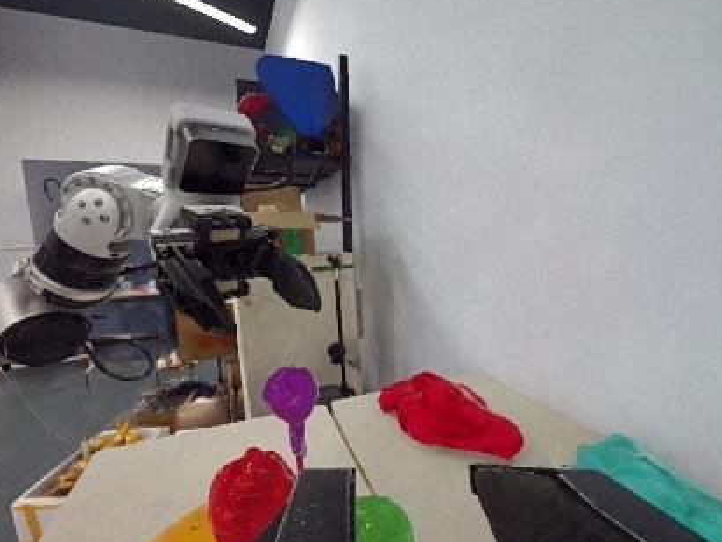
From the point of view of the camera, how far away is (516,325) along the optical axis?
742mm

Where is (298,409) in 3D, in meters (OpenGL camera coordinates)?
(-0.029, -0.065, -0.152)

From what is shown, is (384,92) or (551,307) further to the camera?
(384,92)

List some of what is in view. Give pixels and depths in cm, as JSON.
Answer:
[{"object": "red cloth", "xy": [442, 411], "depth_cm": 55.1}, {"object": "purple lollipop", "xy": [279, 392], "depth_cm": 15.2}]

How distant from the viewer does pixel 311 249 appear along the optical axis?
1.111 m

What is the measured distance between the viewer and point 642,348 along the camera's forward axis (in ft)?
1.699

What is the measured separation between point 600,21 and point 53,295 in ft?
2.698

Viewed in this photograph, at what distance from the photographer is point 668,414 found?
19.28 inches

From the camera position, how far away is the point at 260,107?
1.288 metres

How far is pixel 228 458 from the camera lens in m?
0.526

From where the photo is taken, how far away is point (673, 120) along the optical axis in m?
0.474

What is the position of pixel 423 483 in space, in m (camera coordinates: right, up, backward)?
(0.089, -0.308, -0.471)

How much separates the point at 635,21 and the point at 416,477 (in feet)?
2.451

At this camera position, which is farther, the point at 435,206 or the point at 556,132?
the point at 435,206

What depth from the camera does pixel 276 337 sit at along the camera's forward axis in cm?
113.7

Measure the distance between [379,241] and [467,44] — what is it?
0.705 m

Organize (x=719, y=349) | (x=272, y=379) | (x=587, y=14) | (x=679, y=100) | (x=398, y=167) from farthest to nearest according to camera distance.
(x=398, y=167) > (x=587, y=14) > (x=679, y=100) > (x=719, y=349) > (x=272, y=379)

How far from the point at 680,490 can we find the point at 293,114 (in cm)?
148.2
